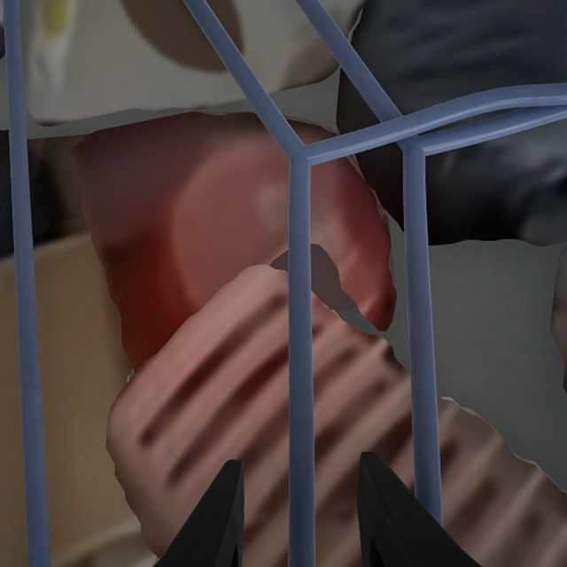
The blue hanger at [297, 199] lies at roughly 128 millimetres from the camera.
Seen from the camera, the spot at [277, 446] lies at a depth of 124 millimetres.
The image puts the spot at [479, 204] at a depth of 145 millimetres.
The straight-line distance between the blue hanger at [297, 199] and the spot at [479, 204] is 55 millimetres.
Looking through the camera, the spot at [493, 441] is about 123 millimetres away.
